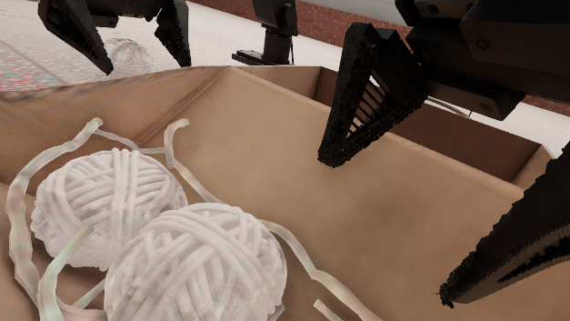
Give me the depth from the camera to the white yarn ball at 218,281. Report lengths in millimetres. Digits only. 94
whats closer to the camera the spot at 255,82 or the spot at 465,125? spot at 255,82
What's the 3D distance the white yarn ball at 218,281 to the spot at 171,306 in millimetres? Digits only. 17
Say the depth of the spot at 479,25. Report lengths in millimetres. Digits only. 78
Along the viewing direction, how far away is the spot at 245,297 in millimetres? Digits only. 101
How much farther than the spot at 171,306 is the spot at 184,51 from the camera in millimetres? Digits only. 267
